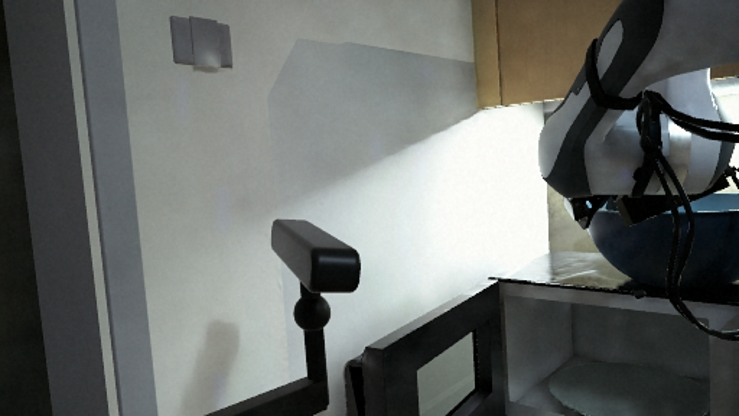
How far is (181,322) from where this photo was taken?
23.21 inches

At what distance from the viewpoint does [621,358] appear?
1.175 metres

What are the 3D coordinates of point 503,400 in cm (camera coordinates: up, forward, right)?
(-34.3, 100.5, 23.8)

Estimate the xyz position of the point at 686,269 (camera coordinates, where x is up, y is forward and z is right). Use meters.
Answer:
(-0.086, 0.790, 0.443)

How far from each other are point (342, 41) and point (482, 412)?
0.626 m

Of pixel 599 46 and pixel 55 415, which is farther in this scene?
pixel 55 415

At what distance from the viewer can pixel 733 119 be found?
3.421 feet

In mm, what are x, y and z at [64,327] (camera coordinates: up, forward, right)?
(-127, 605, -327)

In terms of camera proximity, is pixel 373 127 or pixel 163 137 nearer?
pixel 163 137

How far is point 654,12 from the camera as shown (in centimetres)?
40.8

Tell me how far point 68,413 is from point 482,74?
0.823 metres

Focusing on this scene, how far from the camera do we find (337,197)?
2.513 feet

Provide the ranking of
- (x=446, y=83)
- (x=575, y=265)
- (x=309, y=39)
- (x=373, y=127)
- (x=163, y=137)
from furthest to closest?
(x=575, y=265) → (x=446, y=83) → (x=373, y=127) → (x=309, y=39) → (x=163, y=137)

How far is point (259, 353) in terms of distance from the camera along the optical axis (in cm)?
66.7

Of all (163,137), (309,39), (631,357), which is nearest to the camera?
(163,137)

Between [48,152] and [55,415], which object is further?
[55,415]

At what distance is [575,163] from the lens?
55.2 cm

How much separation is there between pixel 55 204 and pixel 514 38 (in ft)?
2.498

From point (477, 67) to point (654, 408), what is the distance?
66.4 centimetres

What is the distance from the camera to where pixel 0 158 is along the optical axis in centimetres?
198.6

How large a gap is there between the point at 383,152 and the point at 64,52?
441 mm

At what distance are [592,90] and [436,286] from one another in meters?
0.529

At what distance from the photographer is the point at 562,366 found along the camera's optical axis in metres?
1.189
